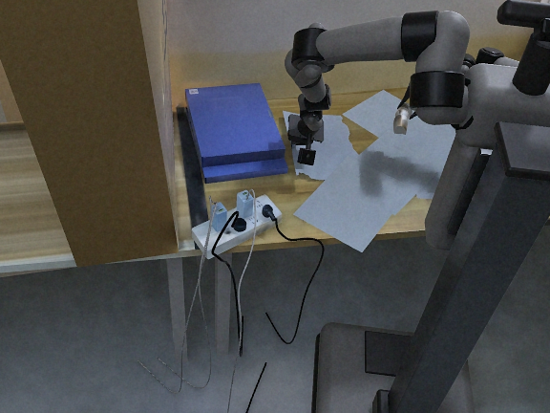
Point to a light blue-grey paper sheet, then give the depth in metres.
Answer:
(384, 155), 1.790 metres

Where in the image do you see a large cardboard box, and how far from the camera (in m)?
(89,100), 1.112 m

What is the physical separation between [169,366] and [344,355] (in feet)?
1.96

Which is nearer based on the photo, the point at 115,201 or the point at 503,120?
the point at 503,120

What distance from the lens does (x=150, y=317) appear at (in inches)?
85.20

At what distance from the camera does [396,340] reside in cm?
192.5

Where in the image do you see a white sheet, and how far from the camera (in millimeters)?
(352, 205), 1637 millimeters

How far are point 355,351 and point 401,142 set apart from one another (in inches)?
26.02

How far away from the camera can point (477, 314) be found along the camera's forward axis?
1247mm

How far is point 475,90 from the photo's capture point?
3.490 feet

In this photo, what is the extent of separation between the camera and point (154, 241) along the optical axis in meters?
1.43

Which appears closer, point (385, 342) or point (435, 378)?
point (435, 378)

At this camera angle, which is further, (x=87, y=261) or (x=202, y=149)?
(x=202, y=149)

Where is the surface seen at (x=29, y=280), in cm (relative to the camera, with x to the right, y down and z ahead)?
(-91.2, 27.5, 223.7)

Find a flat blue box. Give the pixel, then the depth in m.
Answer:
(222, 172), 1.656 m

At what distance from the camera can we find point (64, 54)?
1.04 meters

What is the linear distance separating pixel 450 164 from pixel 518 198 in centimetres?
21.3

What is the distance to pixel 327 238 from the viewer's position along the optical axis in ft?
5.09

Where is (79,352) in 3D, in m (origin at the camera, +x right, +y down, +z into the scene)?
(-0.663, 0.494, 2.048)

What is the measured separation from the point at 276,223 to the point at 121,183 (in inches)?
16.36

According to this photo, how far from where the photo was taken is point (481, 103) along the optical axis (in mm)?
1059

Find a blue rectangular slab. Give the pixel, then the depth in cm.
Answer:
(216, 125), 173.2 cm
